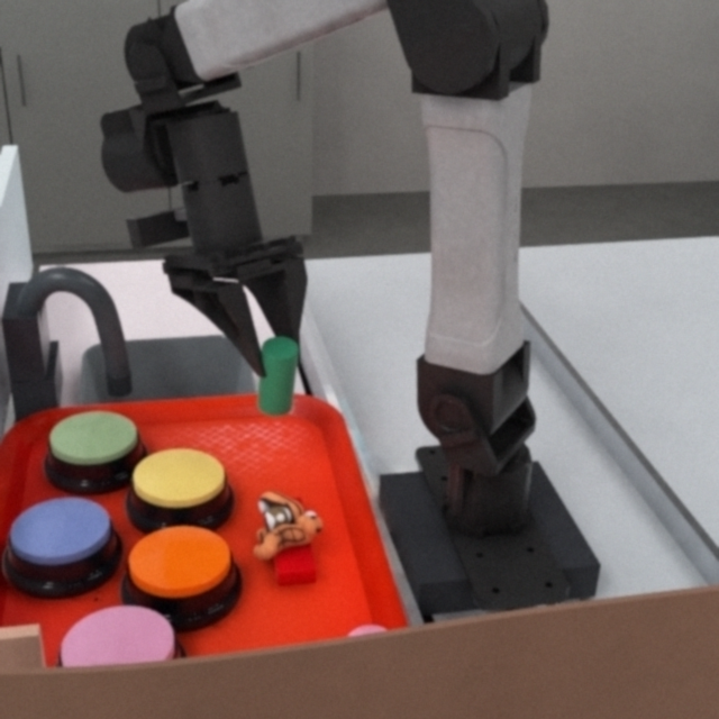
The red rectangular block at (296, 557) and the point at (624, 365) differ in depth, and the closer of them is the red rectangular block at (296, 557).
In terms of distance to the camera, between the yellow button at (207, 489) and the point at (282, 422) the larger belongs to the point at (282, 422).
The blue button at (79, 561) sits 76 cm from the camera.
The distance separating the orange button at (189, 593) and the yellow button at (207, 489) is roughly 11 cm.
